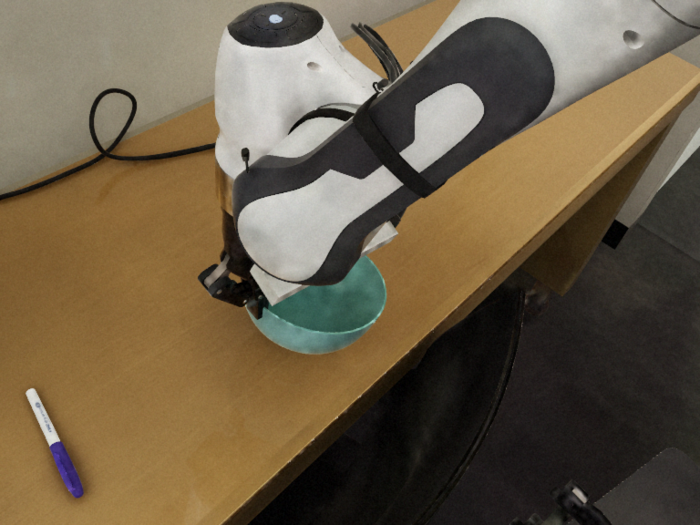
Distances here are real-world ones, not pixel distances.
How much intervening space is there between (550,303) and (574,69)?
189.4cm

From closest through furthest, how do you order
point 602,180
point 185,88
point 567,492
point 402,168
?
point 402,168
point 567,492
point 185,88
point 602,180

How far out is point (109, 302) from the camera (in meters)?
0.902

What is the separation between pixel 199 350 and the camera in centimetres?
87.9

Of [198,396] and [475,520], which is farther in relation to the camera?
[475,520]

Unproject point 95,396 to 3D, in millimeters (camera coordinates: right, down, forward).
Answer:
(-280, 147, 813)

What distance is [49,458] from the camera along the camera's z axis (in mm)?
756

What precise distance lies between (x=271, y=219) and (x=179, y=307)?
476 mm

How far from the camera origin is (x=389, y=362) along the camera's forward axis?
0.921 m

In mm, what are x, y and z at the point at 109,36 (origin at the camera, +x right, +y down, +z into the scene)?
(-333, -314, 1024)

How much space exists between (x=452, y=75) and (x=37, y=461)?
60.5 centimetres

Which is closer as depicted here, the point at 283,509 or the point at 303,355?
the point at 303,355

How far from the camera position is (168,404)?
82.3 cm

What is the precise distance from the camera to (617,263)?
93.19 inches

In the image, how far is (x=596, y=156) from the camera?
131.8 centimetres

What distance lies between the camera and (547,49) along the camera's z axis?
36.3 cm

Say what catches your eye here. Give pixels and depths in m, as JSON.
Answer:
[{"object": "black power cord", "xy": [6, 196], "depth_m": 0.979}]

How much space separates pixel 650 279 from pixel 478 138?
2151 mm
